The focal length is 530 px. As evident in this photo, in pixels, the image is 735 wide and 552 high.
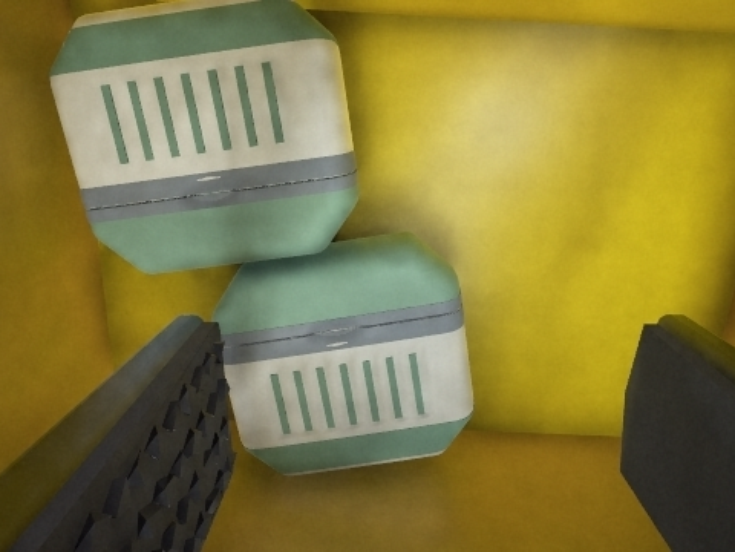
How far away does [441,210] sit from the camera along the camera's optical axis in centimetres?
10.9

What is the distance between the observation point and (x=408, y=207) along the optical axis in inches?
4.30

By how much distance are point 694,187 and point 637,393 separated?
0.057 meters

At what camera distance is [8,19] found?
0.277 feet

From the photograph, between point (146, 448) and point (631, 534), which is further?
point (631, 534)

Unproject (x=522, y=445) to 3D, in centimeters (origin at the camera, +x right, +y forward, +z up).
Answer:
(3.6, 12.0, -3.9)

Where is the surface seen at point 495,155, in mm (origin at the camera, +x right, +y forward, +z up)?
(26, 106, 24)

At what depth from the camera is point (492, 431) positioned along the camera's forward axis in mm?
125

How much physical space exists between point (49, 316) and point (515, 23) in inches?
4.03

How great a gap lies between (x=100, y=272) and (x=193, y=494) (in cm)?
6.9

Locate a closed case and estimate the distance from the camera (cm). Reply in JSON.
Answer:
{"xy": [369, 339], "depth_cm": 9.4}

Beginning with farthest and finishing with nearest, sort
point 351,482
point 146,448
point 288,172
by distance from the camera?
point 351,482, point 288,172, point 146,448

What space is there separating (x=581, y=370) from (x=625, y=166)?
4.6 centimetres

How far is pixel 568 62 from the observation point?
100 millimetres

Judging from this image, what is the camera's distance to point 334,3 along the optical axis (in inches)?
3.67

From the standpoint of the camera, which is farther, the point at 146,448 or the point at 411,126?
the point at 411,126

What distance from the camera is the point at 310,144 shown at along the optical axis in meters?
0.085

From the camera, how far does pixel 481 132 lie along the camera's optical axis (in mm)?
104
